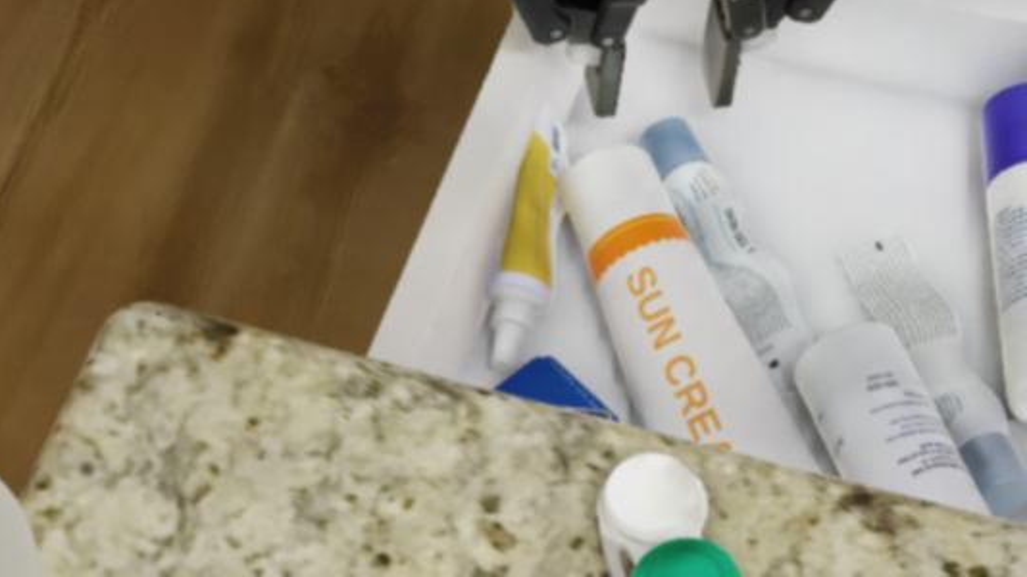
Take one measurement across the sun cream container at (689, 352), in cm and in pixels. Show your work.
True span ≈ 4.1 cm
Endpoints: (629, 386), (738, 325)
Span in the image = √((738 − 629)² + (386 − 325)²) = 125 px
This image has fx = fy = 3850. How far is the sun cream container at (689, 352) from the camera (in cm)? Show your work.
Distance from the camera = focal length × true span / span in the image = 3850 × 4.1 / 125 = 126.3 cm
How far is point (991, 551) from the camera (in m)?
1.101
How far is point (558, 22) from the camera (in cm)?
126.6
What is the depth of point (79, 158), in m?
2.256
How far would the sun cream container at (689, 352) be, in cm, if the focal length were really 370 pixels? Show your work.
Distance from the camera = focal length × true span / span in the image = 370 × 4.1 / 125 = 12.1 cm
